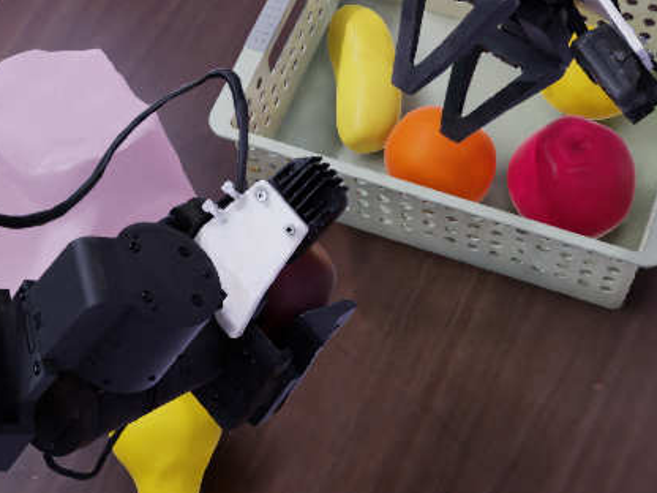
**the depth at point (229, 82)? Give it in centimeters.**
83.5 centimetres

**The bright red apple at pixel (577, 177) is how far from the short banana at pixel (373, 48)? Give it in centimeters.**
18.3 centimetres

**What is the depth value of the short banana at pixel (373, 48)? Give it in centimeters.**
114.5 centimetres

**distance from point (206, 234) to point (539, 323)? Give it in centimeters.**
31.1 centimetres

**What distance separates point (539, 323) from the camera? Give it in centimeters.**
108.1 centimetres

